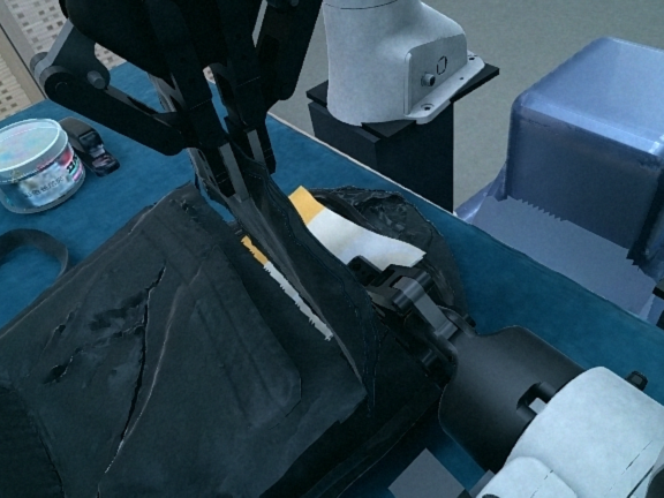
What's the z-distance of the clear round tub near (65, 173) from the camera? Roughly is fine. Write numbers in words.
sixty-five centimetres
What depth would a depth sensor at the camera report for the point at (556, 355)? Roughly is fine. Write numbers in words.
twenty-seven centimetres
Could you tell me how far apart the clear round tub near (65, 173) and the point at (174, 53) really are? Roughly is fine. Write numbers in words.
fifty-one centimetres
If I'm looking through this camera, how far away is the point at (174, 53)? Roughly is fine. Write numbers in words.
twenty-one centimetres
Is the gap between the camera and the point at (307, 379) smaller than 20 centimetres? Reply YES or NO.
NO
